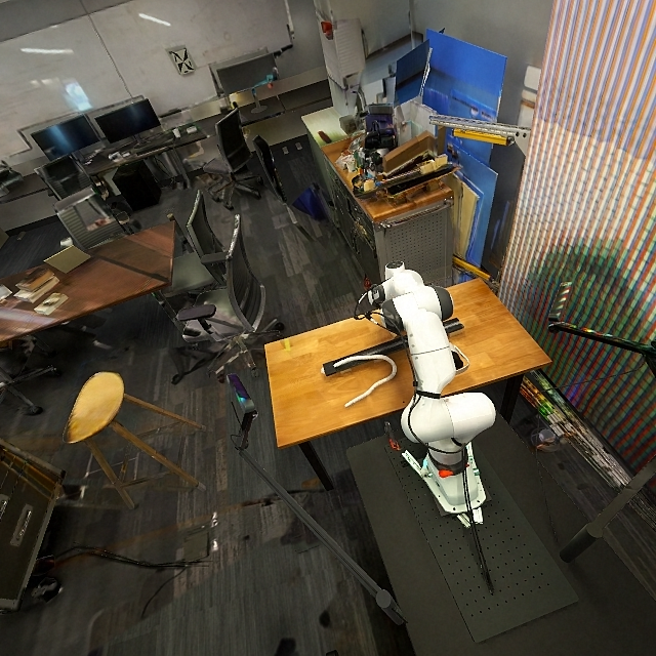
Input: Find the real distance, not the image one, between the spot at pixel (196, 318) and the spot at pixel (481, 294). Use a full sentence.
Output: In the real scene, the spot at pixel (196, 318) and the spot at pixel (481, 294) are separated by 1.64 m, point to point.
Input: Is the chair at pixel (246, 305) farther from the camera than the stool at pixel (86, 421), or is it the other way around? Use a full sentence.
Output: Between the chair at pixel (246, 305) and the stool at pixel (86, 421), the one lying at greater depth is the chair.
Input: How far off is the black channel rail at pixel (393, 349) from whoever took this picture? Use a full sentence.
Output: The range from the camera to the black channel rail at pixel (393, 349) is 1.68 m.
Input: How far is the spot at pixel (539, 353) from me, looking through this camera? Use a full sentence.
Output: The distance between the lens and the spot at pixel (539, 353) is 1.57 m.
Input: I'd like the distance from the camera to the spot at pixel (196, 318). Use a full sentence.
Output: In this image, the depth of the spot at pixel (196, 318) is roughly 2.26 m.
Input: Please report the distance between the lens and the spot at pixel (485, 330). Use a full sentence.
Output: The spot at pixel (485, 330) is at a depth of 1.71 m.
Input: Where along the depth axis is the spot at pixel (481, 294), counting from the camera? Use a full sentence.
Output: From where the picture was taken, the spot at pixel (481, 294) is about 1.86 m away.
Input: What's the straight distance from the stool at pixel (86, 421) over to the black channel rail at pixel (393, 349)? Use a full sentence.
Output: The distance separating the stool at pixel (86, 421) and the black channel rail at pixel (393, 349) is roughly 1.53 m.
